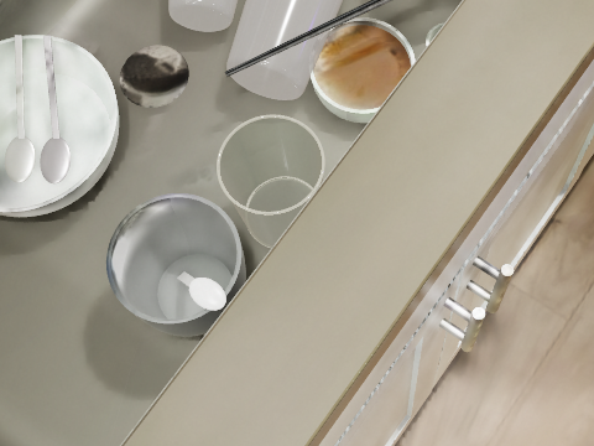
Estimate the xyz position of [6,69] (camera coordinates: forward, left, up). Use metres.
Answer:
(0.901, 0.274, 0.144)

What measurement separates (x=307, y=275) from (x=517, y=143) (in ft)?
0.563

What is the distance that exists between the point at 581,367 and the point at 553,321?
3.28 inches

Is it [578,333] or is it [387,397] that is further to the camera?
[578,333]

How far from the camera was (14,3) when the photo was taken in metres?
0.895

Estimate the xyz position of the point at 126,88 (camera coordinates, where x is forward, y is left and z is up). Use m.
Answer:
(0.914, 0.163, 0.129)

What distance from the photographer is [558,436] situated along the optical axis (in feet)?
4.888

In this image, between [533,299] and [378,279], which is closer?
[378,279]

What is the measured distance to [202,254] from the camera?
2.779 feet

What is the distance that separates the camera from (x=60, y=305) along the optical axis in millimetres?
846

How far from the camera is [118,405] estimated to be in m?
0.811

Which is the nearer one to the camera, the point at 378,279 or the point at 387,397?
the point at 378,279

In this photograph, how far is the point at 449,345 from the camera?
1.207 m

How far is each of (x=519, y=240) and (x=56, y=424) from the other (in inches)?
27.90

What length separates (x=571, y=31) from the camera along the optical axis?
685 mm

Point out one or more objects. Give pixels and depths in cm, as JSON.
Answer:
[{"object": "spoon", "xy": [20, 159], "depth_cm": 88.6}]

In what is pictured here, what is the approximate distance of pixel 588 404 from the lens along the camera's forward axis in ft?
4.932

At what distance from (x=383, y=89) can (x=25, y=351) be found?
392mm
